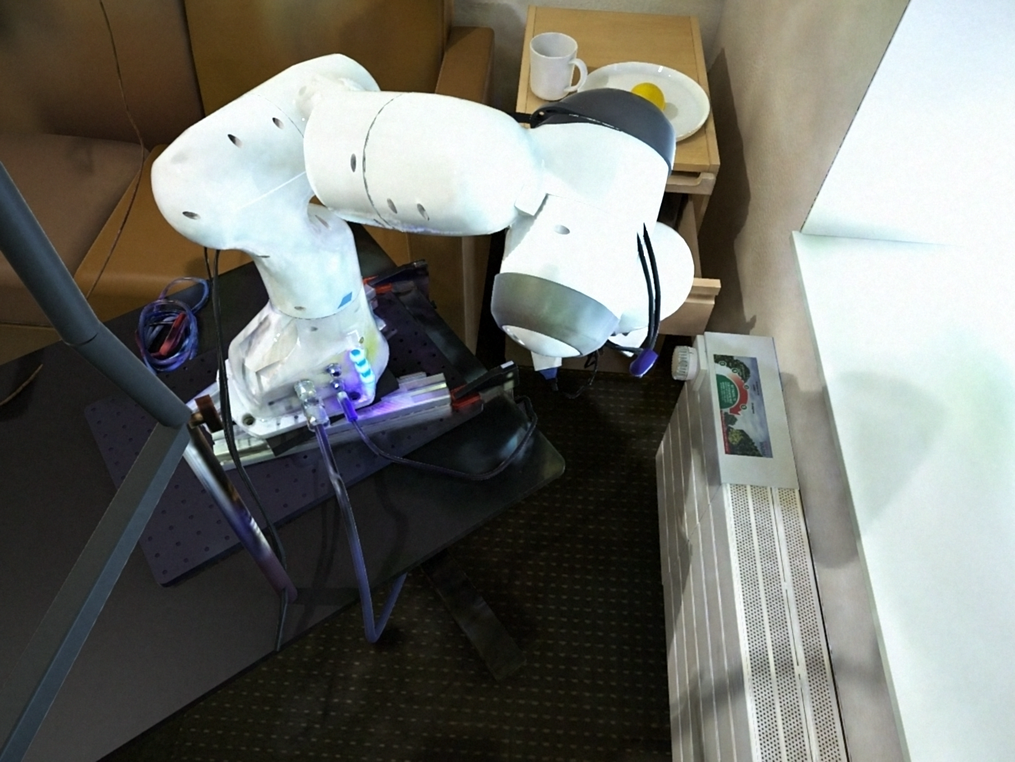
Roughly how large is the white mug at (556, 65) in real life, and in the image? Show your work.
True size ≈ 11.2 cm
Endpoints: (530, 66), (585, 65)
Apparent size = √((585 − 530)² + (66 − 65)²) = 55 px
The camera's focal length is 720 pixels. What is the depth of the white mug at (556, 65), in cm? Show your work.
Depth = focal length × true size / apparent size = 720 × 11.2 / 55 = 146.6 cm
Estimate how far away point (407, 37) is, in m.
1.625
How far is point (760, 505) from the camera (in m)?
1.083
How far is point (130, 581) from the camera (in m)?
0.852
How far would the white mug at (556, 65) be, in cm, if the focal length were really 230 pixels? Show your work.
Depth = focal length × true size / apparent size = 230 × 11.2 / 55 = 46.8 cm
